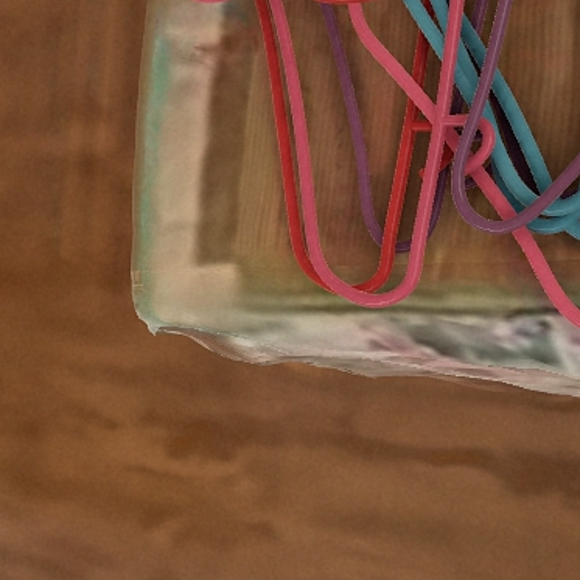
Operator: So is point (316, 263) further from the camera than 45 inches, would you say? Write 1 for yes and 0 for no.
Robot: 0
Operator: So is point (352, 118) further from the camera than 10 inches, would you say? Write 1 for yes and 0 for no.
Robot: 1
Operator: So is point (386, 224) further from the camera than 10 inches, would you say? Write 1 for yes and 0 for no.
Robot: 1
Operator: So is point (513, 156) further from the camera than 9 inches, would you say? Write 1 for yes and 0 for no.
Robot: 1
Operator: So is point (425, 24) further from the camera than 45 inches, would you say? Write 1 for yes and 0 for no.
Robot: 0
